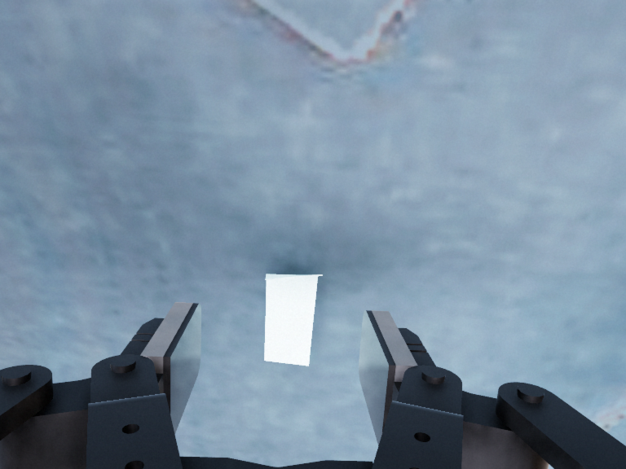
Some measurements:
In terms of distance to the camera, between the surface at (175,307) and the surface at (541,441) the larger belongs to the surface at (175,307).
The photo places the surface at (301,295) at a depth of 7.7 inches.
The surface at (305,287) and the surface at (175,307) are 2.4 inches apart.
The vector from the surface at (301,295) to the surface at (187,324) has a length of 2.7 inches.
